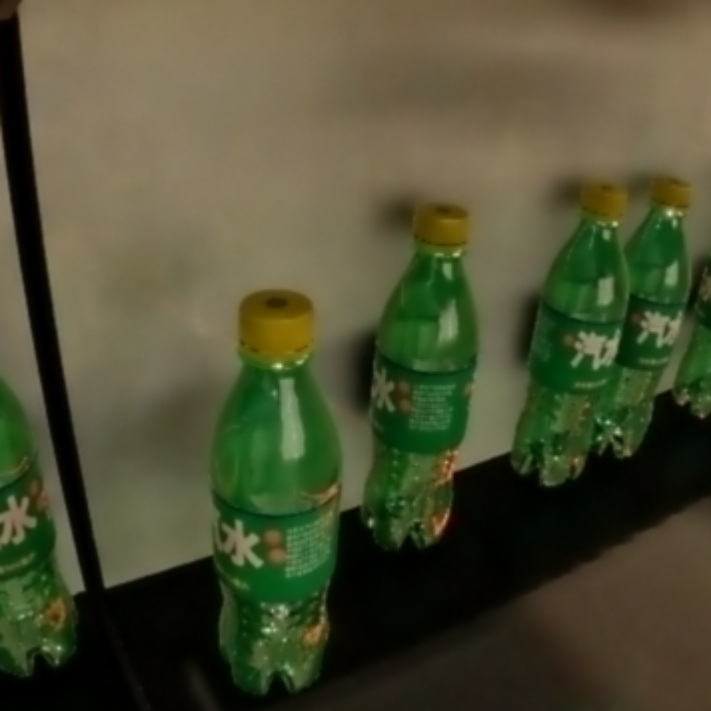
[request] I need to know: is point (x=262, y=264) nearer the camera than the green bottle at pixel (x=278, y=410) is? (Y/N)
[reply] N.
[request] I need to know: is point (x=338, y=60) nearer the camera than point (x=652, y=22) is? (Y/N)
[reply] Y.
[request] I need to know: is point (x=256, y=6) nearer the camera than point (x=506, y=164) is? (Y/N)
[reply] Y.
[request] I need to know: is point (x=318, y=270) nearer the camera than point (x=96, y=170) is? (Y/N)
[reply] N.
